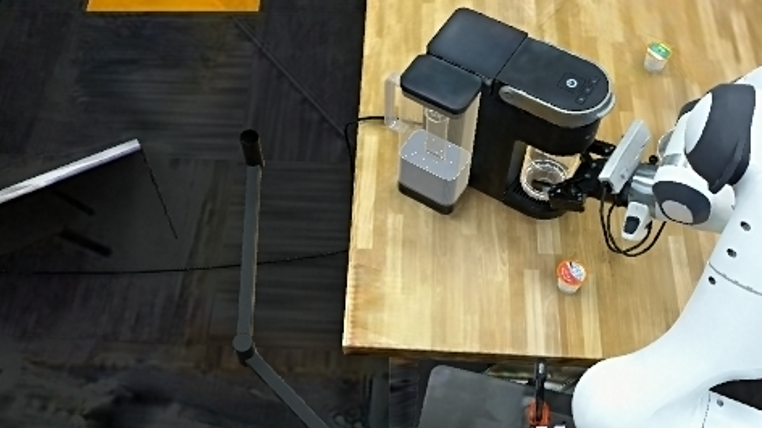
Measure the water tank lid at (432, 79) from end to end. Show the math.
True size: about 12.2 cm
Endpoints: (407, 68), (474, 99)
Size in pixels = sqrt((474 - 407)^2 + (99 - 68)^2) = 74 px
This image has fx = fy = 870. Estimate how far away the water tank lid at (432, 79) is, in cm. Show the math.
Depth = focal length * true size / size in pixels = 870 * 12.2 / 74 = 143.4 cm
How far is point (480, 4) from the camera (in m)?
1.878
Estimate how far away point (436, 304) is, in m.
1.510
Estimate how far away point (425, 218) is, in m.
1.603
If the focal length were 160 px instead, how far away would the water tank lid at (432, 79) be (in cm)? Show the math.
Depth = focal length * true size / size in pixels = 160 * 12.2 / 74 = 26.4 cm
